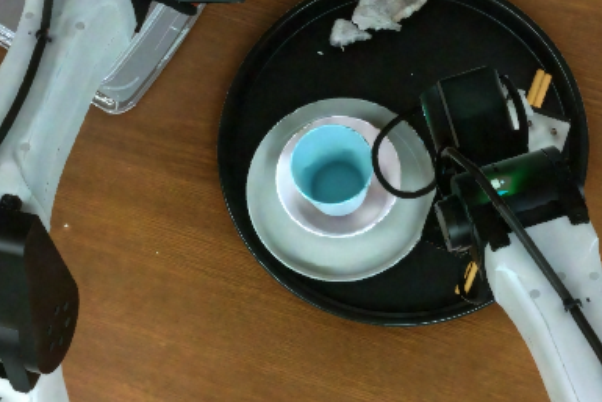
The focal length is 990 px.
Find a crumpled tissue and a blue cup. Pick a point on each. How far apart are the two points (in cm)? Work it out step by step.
Crumpled tissue: at (391, 11), depth ≈ 99.2 cm
Blue cup: at (327, 152), depth ≈ 95.4 cm
Difference across the image ≈ 16.0 cm
Depth difference = 99.2 - 95.4 = 3.8 cm
Total distance = √(difference across the image² + depth difference²) = √(16.0² + 3.8²) = 16.4 cm
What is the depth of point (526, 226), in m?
0.58
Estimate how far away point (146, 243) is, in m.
1.00
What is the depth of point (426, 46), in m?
1.00
